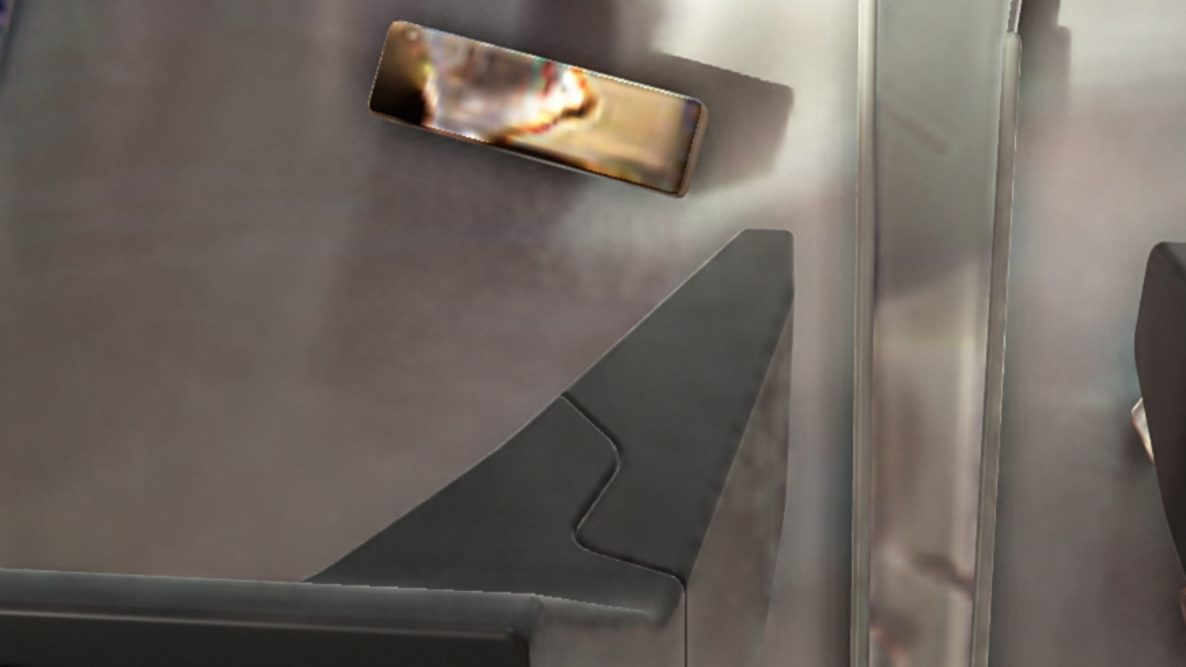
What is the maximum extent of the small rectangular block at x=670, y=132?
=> Best guess, 3.0 cm.
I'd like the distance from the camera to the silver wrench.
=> Depth: 12.2 cm.
